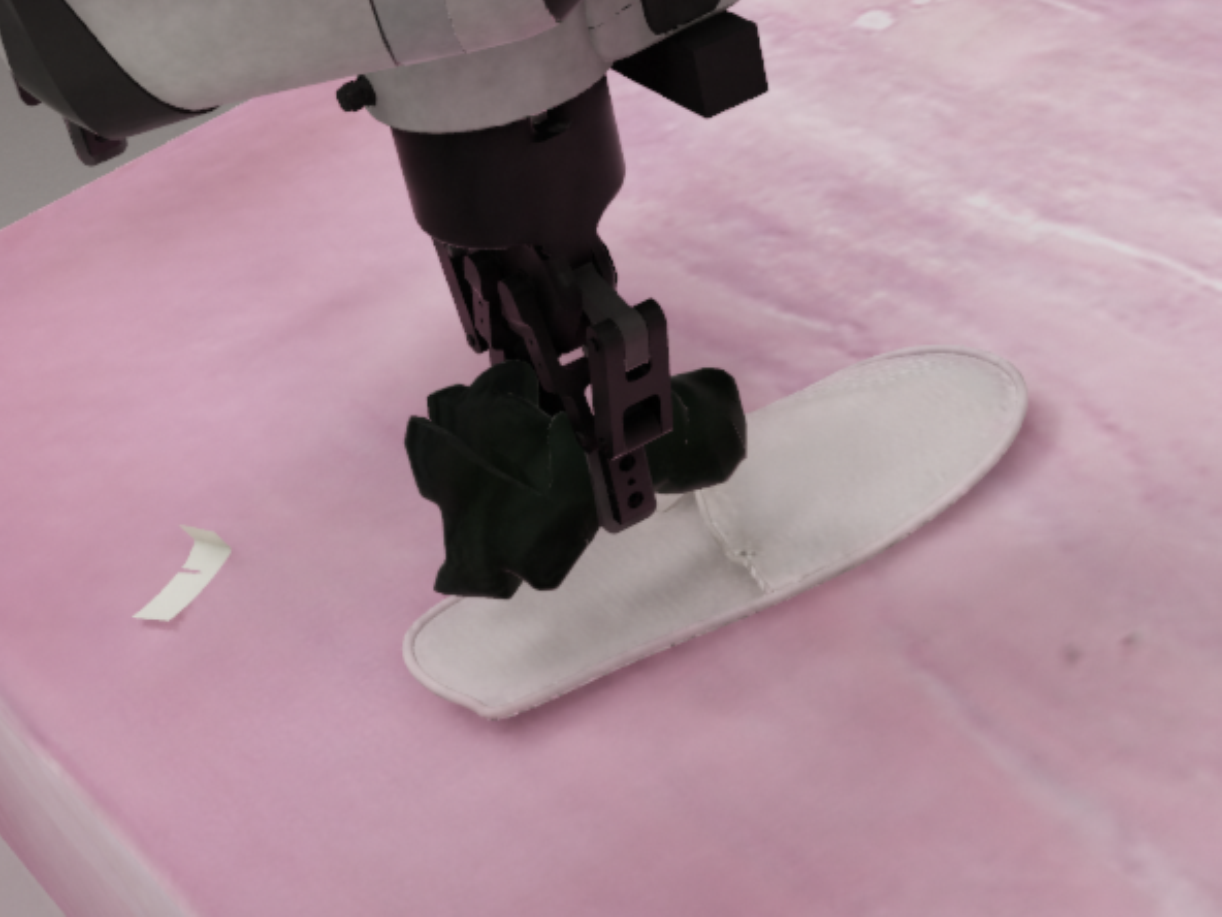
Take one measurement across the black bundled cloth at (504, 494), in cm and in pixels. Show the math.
Physical size ~ 7.8 cm
Edge pixels: (479, 374), (522, 581)
Apparent size = sqrt((522 - 479)**2 + (581 - 374)**2) = 211 px
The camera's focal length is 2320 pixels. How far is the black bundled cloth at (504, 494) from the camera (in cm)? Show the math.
Distance from the camera = focal length * physical size / apparent size = 2320 * 7.8 / 211 = 85.8 cm
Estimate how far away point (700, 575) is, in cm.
89.8
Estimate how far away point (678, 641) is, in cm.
86.7
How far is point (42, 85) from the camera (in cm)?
64.3
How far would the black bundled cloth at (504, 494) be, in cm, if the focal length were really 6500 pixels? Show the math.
Distance from the camera = focal length * physical size / apparent size = 6500 * 7.8 / 211 = 240.3 cm
